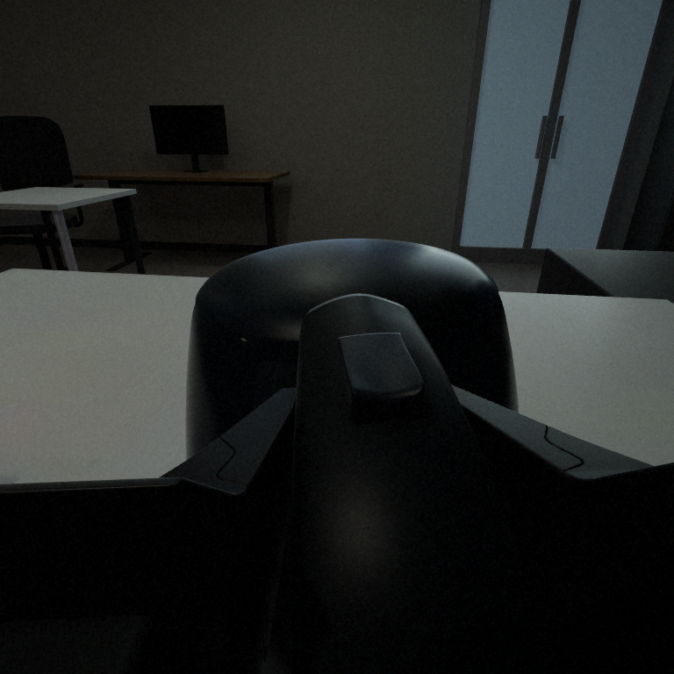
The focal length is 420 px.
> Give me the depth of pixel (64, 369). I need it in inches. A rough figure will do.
Around 20 inches.
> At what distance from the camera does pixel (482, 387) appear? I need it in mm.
About 128 millimeters.
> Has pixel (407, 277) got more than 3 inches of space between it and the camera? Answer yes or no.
yes
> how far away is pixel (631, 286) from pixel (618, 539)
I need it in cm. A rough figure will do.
I get 114 centimeters.
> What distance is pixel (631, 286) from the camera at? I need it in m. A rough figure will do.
The depth is 0.98 meters.
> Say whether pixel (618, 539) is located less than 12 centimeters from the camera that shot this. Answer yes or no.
yes
